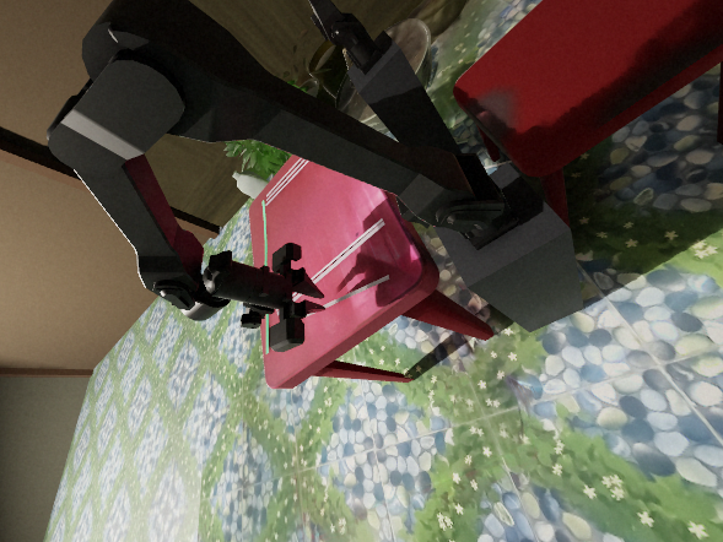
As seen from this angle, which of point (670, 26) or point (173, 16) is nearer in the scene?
point (173, 16)

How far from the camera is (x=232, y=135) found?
0.198 m

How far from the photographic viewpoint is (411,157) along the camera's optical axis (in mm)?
269

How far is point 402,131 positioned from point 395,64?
18.3 cm

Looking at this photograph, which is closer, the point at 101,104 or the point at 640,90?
the point at 101,104

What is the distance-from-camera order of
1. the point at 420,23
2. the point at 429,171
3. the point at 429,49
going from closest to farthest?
1. the point at 429,171
2. the point at 429,49
3. the point at 420,23

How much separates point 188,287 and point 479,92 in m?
0.742

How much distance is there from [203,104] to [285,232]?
0.581m

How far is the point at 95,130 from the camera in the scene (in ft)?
0.571

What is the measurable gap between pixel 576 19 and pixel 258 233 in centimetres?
90.7

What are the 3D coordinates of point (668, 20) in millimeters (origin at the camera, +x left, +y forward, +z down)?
(-518, 442, -423)

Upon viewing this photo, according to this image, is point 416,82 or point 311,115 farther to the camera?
point 416,82

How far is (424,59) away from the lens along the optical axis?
1.123 metres

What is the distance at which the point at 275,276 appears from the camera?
0.444 m

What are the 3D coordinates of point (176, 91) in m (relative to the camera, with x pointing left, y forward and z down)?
(0.104, 0.157, -0.101)

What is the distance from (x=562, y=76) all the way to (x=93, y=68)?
0.720 m

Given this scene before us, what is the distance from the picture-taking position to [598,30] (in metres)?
0.512

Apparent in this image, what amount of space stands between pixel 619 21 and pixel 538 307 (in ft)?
1.823

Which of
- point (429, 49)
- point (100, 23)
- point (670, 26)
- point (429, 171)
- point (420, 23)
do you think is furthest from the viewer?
point (420, 23)

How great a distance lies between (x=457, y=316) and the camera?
607mm

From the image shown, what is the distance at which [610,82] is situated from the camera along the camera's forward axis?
47.1 cm

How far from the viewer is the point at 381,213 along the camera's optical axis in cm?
53.0

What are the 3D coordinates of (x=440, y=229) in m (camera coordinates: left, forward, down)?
(-0.128, 0.437, -0.066)
